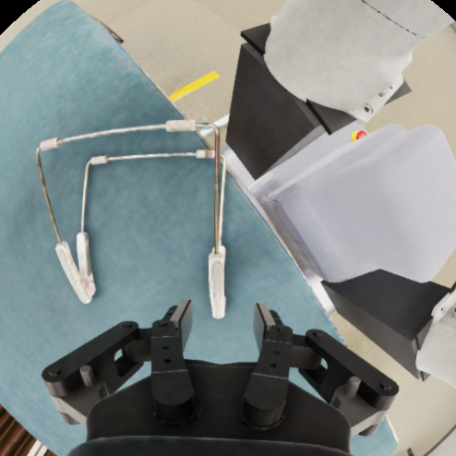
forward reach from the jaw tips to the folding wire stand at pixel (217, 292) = 4.7cm
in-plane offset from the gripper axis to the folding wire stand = 0.6cm to the left; 0.2cm up
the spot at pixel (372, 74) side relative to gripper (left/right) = right
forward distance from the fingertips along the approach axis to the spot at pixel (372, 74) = 0.7cm
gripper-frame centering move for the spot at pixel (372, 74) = 13.2cm to the right; 20.7cm up
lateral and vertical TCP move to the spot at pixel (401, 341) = 32.1cm to the right; 14.1cm down
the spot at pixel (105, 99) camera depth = 17.6cm
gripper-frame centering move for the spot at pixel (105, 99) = 13.5cm to the left; 21.1cm up
